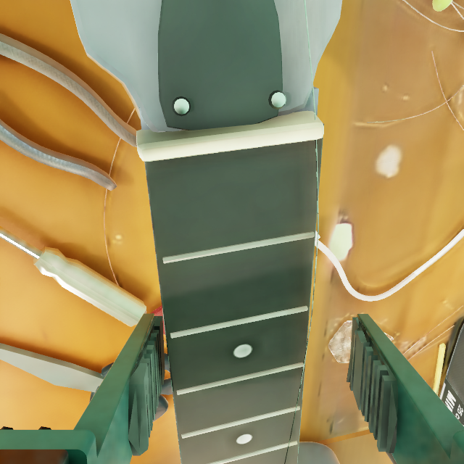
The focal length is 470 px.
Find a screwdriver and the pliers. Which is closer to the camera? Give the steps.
Screwdriver: pixel (102, 294), depth ≈ 24.9 cm
Pliers: pixel (14, 50), depth ≈ 18.1 cm
Comparison: 18.1 < 24.9
Closer: pliers
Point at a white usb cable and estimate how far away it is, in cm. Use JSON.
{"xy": [438, 254], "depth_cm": 31.4}
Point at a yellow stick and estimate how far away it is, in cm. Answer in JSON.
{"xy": [437, 373], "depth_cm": 39.0}
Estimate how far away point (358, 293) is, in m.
0.314
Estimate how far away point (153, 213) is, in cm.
12.3
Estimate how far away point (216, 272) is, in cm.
14.0
